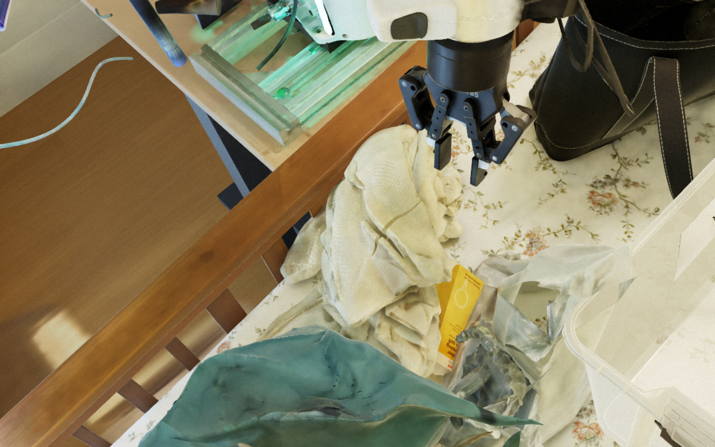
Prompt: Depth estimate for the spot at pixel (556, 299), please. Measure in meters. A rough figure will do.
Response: Depth: 0.67 m.

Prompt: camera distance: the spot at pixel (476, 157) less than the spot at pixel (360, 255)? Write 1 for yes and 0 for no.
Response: 1

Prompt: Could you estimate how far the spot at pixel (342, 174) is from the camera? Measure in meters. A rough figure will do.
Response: I'd say 1.09 m.

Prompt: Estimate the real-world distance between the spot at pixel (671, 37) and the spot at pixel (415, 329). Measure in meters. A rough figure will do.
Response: Somewhere around 0.64 m.

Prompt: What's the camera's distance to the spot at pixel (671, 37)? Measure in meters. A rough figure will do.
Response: Maybe 1.16 m.

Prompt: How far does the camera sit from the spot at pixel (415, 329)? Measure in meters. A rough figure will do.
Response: Roughly 0.87 m from the viewpoint.

